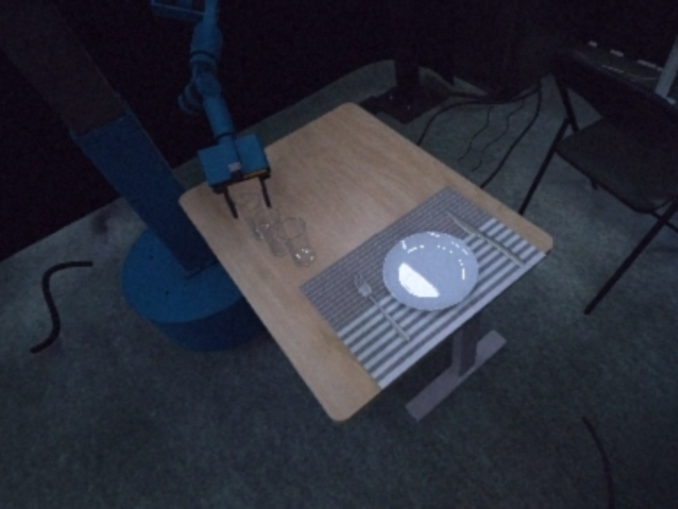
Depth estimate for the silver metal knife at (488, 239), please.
0.930 metres.
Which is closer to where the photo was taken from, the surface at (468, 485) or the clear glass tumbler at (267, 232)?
The clear glass tumbler at (267, 232).
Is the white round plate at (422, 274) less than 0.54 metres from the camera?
No.
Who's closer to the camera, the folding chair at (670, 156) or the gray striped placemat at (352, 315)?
The gray striped placemat.
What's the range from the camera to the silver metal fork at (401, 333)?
0.840 metres.
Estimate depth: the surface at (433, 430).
1.285 metres.
